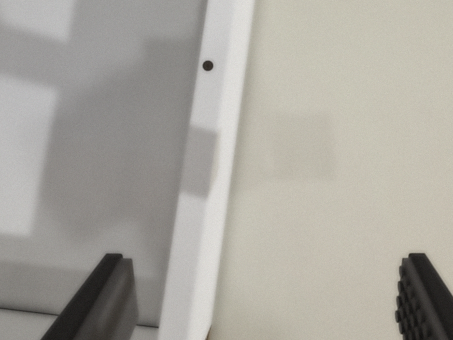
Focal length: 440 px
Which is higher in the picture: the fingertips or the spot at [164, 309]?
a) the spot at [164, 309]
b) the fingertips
b
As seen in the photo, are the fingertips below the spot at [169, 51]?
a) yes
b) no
a
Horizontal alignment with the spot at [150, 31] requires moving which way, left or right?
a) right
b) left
b
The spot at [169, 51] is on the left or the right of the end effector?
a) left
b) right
a
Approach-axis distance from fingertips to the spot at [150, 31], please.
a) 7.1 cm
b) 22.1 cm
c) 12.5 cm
c
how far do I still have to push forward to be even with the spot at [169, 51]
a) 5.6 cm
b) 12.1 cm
b
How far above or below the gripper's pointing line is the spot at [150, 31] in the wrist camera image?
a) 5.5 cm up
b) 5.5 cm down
a
